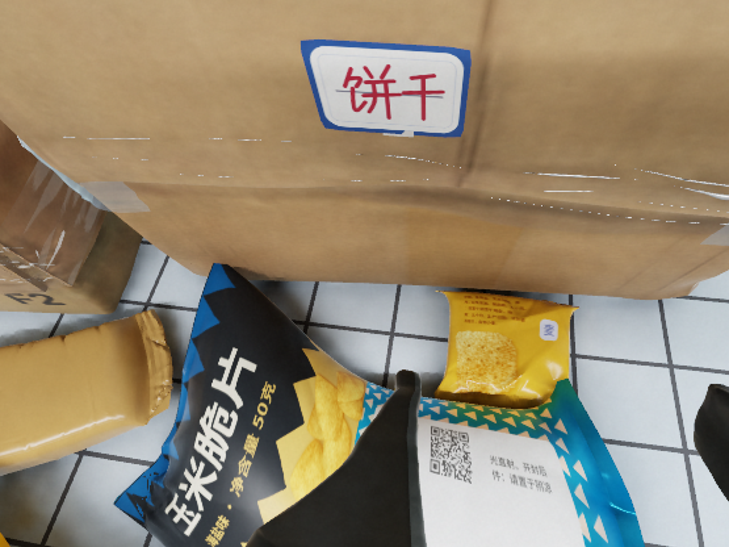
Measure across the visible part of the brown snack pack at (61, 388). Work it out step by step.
Real size: about 5.7 cm
Edge pixels: (50, 338), (75, 452)
Size in the image = sqrt((75 - 50)^2 + (452 - 338)^2) = 117 px
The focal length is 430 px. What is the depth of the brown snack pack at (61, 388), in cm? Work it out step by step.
Depth = focal length * real size / size in the image = 430 * 5.7 / 117 = 20.9 cm
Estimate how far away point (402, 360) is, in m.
0.23
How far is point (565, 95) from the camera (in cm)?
10.3
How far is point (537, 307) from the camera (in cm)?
21.7
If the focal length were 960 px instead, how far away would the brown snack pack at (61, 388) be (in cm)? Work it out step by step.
Depth = focal length * real size / size in the image = 960 * 5.7 / 117 = 46.8 cm
